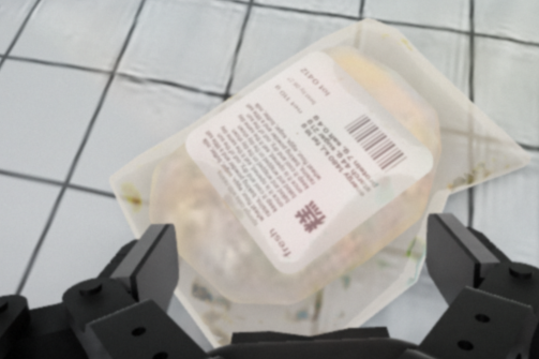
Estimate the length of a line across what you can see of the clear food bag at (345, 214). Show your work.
Physical size: about 9.4 cm
Endpoints: (253, 81), (400, 294)
Size in the image = sqrt((400 - 253)^2 + (294 - 81)^2) = 259 px
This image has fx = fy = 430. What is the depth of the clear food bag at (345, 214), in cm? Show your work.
Depth = focal length * physical size / size in the image = 430 * 9.4 / 259 = 15.6 cm
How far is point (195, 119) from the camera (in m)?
0.196
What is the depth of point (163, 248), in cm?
13.1
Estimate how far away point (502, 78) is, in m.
0.202
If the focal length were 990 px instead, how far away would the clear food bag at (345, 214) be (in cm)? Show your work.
Depth = focal length * physical size / size in the image = 990 * 9.4 / 259 = 35.9 cm
